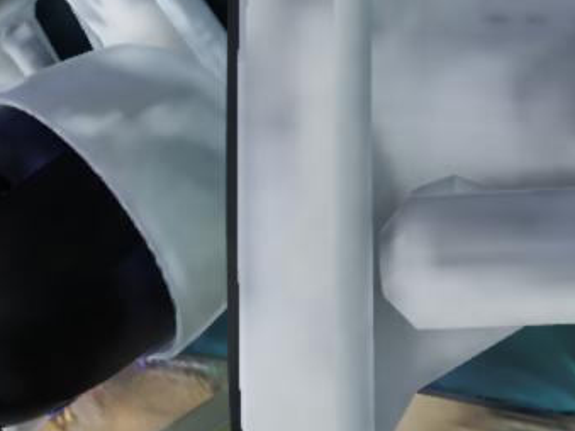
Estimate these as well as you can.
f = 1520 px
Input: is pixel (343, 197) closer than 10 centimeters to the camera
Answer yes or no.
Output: No
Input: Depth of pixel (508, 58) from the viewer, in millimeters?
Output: Approx. 150 millimeters
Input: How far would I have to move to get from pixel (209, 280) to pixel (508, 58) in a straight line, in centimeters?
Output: Approx. 36.6 centimeters
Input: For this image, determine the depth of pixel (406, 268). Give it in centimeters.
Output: Approx. 14.6 centimeters
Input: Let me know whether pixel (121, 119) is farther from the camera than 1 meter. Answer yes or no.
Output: No
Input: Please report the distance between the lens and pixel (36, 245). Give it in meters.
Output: Approx. 0.478 meters
